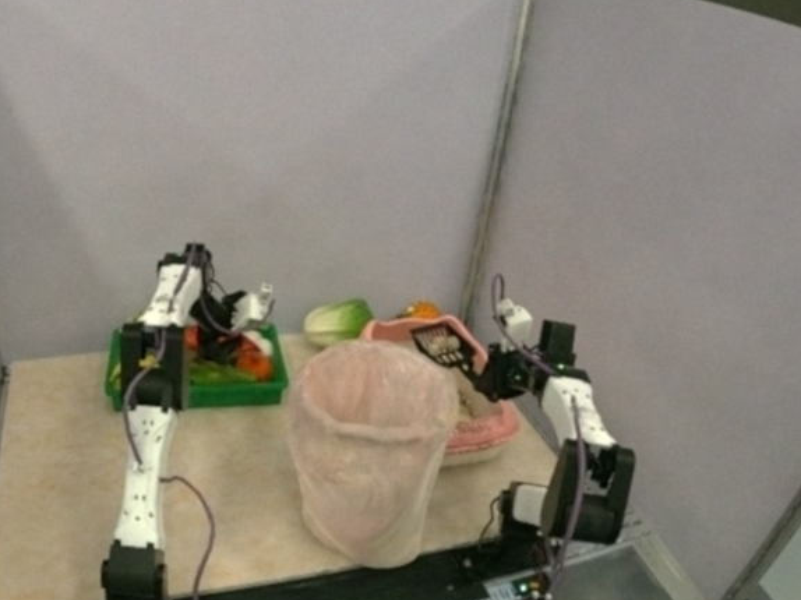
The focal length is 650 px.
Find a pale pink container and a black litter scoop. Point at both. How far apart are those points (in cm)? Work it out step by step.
Pale pink container: at (341, 487), depth: about 86.6 cm
Black litter scoop: at (469, 352), depth: about 125.1 cm
Offset in the image plane: about 33.5 cm
Depth offset = 125.1 - 86.6 = 38.5 cm
Total distance = sqrt(offset in the image plane^2 + depth offset^2) = sqrt(33.5^2 + 38.5^2) = 51.0 cm
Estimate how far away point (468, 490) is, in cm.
119.9
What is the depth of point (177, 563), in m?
1.004
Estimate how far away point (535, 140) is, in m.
1.339
